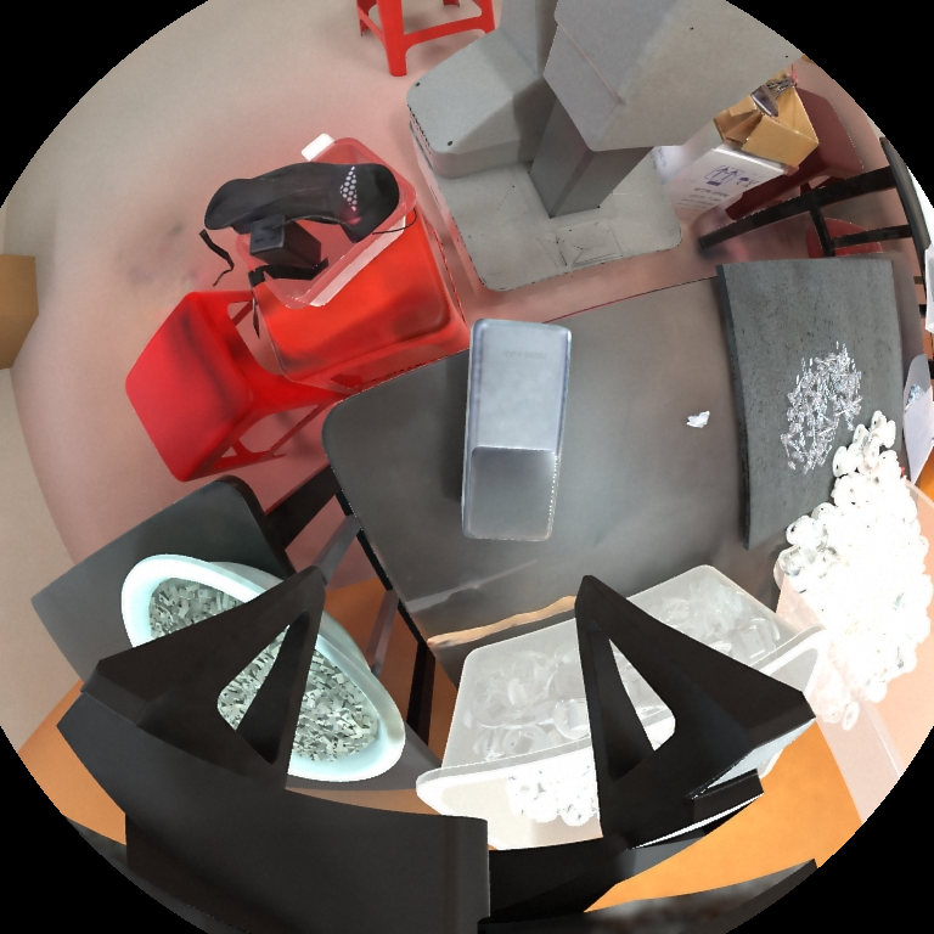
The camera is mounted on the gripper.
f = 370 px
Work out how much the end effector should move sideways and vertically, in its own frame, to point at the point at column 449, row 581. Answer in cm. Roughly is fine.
1 left and 12 down
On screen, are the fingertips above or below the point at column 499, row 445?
below
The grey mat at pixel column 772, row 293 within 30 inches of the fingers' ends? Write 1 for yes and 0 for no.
1
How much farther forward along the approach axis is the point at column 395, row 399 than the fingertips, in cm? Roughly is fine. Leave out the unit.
16
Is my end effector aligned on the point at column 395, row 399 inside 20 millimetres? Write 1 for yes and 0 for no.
0
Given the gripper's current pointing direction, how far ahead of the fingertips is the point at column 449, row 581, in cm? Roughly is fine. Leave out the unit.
13
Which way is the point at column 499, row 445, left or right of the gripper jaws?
right
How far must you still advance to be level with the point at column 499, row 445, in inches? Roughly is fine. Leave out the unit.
4
